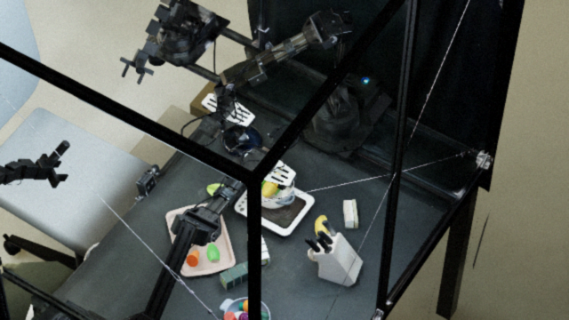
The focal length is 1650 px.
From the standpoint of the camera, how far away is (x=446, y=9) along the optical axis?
4275 millimetres

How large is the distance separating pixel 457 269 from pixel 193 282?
3.175 ft

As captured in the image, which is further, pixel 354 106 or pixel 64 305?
pixel 354 106

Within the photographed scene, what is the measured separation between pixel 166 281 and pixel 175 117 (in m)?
1.244

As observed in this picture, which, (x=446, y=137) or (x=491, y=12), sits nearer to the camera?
(x=491, y=12)

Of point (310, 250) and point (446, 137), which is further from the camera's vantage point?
point (446, 137)

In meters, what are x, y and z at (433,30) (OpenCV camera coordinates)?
(0.394, -0.342, 4.377)

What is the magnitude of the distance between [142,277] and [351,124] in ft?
2.396

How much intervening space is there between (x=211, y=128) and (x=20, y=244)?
1130 mm

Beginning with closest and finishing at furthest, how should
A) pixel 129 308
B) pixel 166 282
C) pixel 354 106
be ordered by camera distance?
pixel 166 282 → pixel 129 308 → pixel 354 106

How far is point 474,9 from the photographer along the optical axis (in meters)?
4.220

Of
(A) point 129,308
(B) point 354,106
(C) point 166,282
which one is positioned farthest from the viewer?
(B) point 354,106

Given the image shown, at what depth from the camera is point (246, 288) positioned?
4.366 meters

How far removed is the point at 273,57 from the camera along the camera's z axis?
14.195ft

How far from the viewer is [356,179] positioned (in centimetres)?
458.8

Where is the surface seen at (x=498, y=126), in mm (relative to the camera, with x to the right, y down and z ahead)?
(584, -91, 4516)

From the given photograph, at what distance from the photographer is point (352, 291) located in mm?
4366

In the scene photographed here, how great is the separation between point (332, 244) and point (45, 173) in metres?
0.777

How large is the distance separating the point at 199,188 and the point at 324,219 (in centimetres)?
36.6

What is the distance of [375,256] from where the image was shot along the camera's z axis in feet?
14.545

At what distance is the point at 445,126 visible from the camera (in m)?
4.645

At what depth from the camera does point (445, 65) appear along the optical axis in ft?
14.561

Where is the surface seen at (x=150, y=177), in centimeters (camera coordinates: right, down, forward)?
(-36.6, 4.7, 452.1)
